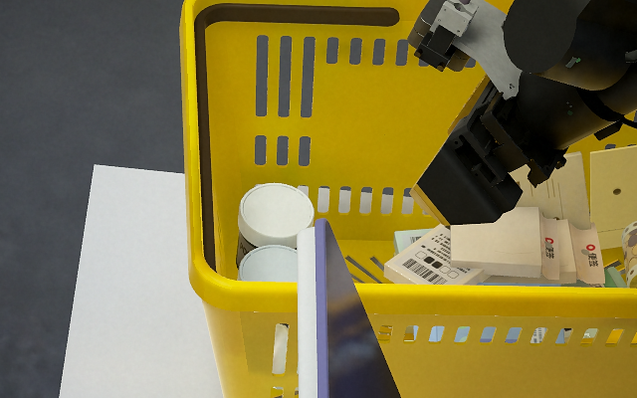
camera range to pixel (472, 51)	1.60 m.
pixel (337, 321) depth from viewpoint	1.44 m.
straight-line distance pixel (606, 36) to pixel (309, 360)	0.28 m.
Distance (pixel (266, 166), pixel (337, 321))	0.42 m.
